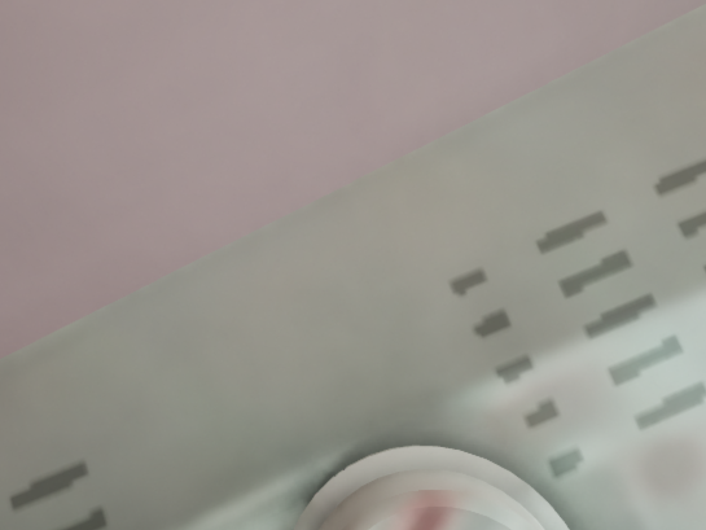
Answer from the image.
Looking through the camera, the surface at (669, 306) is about 15.3 cm away.
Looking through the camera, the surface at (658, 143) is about 16.4 cm away.
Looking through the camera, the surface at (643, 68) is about 17.0 cm away.
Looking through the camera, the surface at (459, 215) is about 16.1 cm away.
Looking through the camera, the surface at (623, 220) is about 15.9 cm away.
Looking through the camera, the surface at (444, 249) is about 15.8 cm away.
